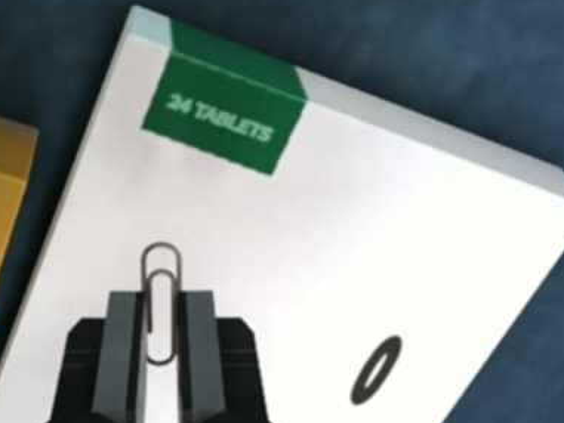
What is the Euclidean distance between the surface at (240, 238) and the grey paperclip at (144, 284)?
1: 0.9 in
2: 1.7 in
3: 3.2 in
2
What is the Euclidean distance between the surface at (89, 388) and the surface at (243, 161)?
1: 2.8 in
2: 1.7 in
1
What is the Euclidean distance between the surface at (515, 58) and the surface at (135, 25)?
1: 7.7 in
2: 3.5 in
2
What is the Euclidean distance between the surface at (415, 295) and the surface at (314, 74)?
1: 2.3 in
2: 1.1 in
1
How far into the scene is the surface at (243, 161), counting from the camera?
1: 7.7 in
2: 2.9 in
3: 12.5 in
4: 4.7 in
1
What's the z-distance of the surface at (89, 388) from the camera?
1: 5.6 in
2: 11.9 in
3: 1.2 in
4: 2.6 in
1
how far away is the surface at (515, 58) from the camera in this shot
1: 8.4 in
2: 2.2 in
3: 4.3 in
1
